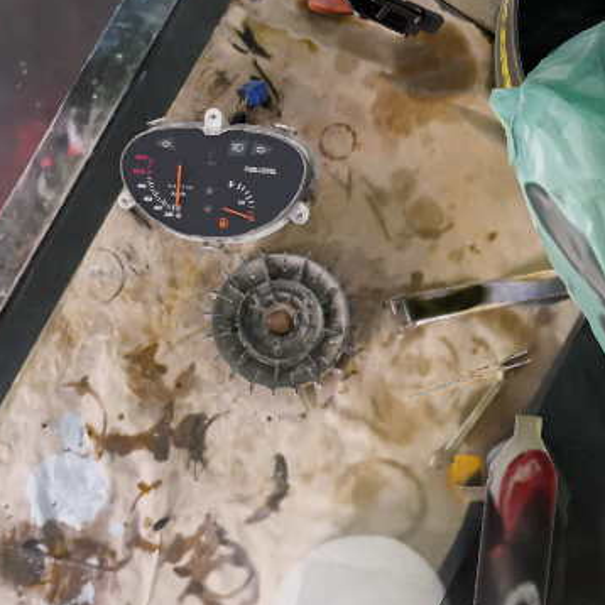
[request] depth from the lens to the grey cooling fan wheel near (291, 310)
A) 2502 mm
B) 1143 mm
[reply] B
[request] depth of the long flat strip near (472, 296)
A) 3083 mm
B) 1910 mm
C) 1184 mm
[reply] C
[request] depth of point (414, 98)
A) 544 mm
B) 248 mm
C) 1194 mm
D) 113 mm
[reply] C
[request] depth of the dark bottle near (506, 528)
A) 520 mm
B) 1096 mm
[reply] B
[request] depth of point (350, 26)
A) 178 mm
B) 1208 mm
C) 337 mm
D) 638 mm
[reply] B
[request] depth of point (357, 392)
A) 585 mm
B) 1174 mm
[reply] B
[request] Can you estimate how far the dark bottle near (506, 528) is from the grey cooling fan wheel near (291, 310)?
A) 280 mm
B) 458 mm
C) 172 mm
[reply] A
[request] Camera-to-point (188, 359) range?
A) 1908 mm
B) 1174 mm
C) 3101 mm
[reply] B
